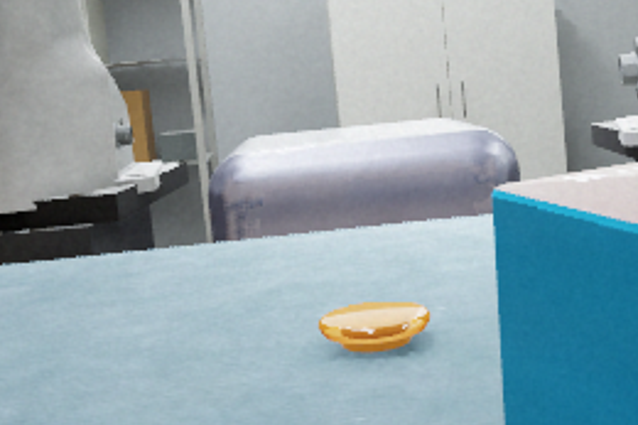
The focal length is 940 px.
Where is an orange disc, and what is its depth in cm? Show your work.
Location: (384, 332)
Opposite edges: (319, 326), (423, 326)
Size in pixels = 423 - 319 = 104 px
Real size ≈ 2.7 cm
Distance from the camera = focal length × real size / size in pixels = 940 × 2.7 / 104 = 24.4 cm
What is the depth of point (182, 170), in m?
0.75
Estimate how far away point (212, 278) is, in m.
0.36
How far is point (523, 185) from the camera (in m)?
0.13
